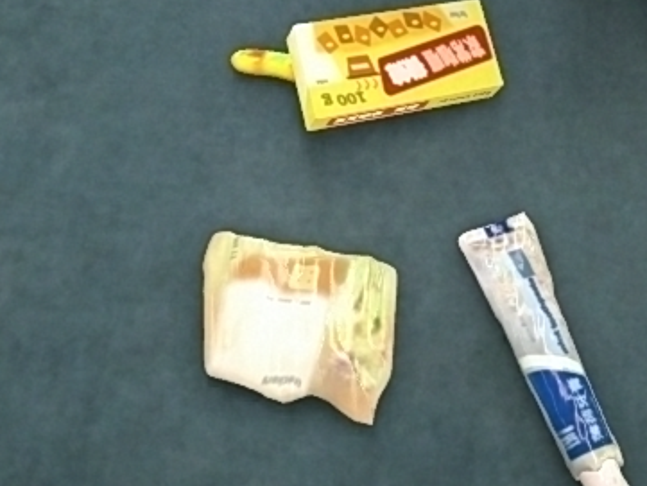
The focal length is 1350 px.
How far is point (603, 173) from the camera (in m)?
0.987
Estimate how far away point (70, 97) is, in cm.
101.0
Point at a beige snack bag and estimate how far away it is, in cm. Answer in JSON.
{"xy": [262, 305], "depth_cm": 91.6}
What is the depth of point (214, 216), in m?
0.975
